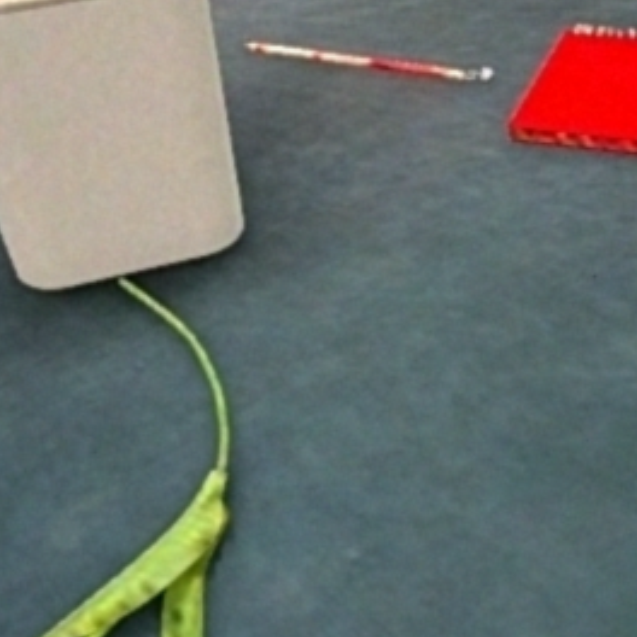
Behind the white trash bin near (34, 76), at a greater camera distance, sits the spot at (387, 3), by three hundred seventy-eight millimetres.
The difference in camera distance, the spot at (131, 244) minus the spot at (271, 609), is one hundred seventy-one millimetres.
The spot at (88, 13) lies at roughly four hundred sixty millimetres from the camera.
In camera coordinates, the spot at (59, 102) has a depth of four hundred eighty-three millimetres.
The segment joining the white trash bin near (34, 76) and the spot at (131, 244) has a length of one hundred seven millimetres.
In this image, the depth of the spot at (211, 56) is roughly five hundred one millimetres.
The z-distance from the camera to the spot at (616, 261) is five hundred eleven millimetres.
